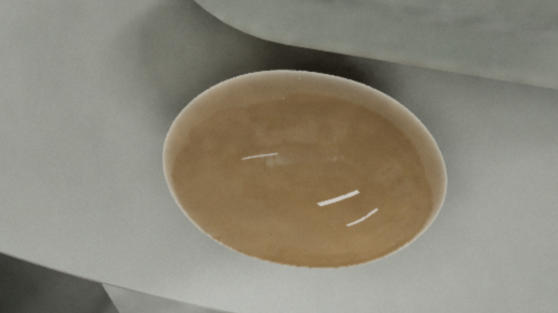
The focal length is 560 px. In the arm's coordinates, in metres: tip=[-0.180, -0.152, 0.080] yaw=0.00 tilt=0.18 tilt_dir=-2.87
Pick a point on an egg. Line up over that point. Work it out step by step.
Egg: at (339, 166)
Spot straight below the gripper: (331, 209)
Error right in the picture ≈ 0.000 m
Error up in the picture ≈ 0.008 m
Picture right, in the arm's axes = (cos(yaw), sin(yaw)) = (cos(0.00), sin(0.00)) = (1.000, 0.000)
Picture up, in the arm's axes = (-sin(yaw), cos(yaw)) = (0.000, 1.000)
Move = error right × picture right + error up × picture up = 0.000 × (1.000, 0.000) + 0.008 × (0.000, 1.000) = (0.000, 0.008) m
Target = tip + move = (-0.180, -0.152) + (0.000, 0.008) = (-0.180, -0.144) m
Distance to move = √(0.000² + 0.008²) = 0.008 m
Lined up to begin with (within 0.02 m)? 0.008 < 0.02, so yes
